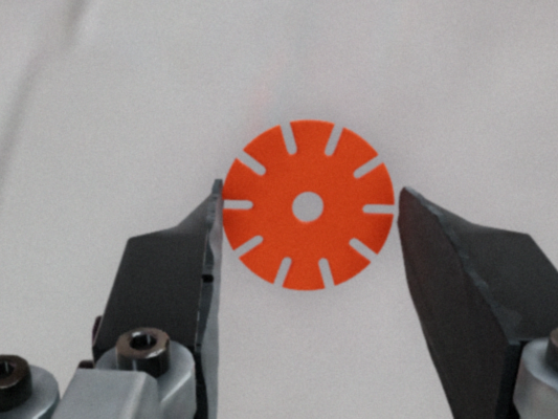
The spot at pixel 522,329 and the orange notched disc @ 274,206 differ in depth, and the closer of them is the spot at pixel 522,329.
The camera is separated from the spot at pixel 516,369 by 7.7 centimetres.
The distance between the lens and the spot at pixel 152,311 is 8.1 centimetres.
The camera sees the spot at pixel 520,403 at a depth of 7.2 centimetres.
